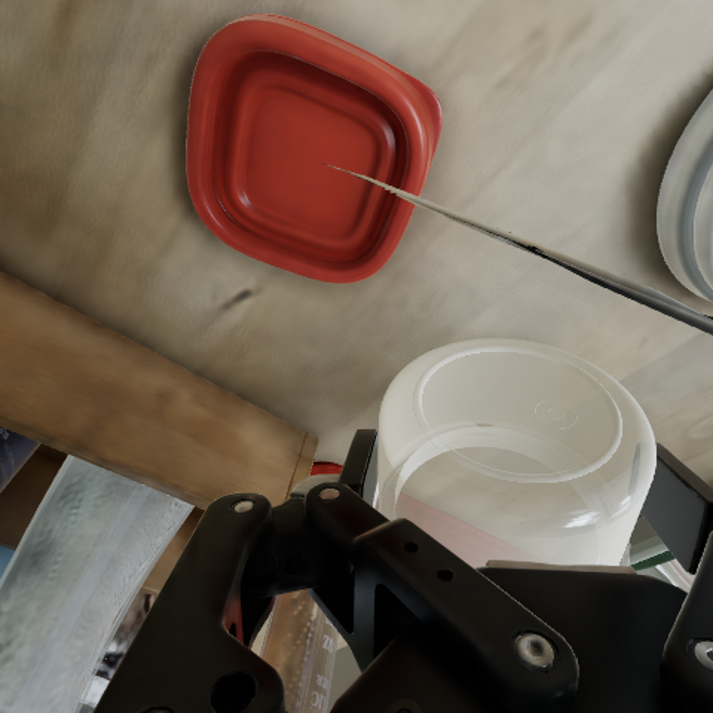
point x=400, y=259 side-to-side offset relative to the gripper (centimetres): 4 to the left
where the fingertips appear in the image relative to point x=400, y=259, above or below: below
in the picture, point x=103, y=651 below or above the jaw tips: below
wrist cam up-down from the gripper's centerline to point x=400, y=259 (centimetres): 7 up
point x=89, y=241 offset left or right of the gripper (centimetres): 15 to the left
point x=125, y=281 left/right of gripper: left
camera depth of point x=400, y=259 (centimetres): 16
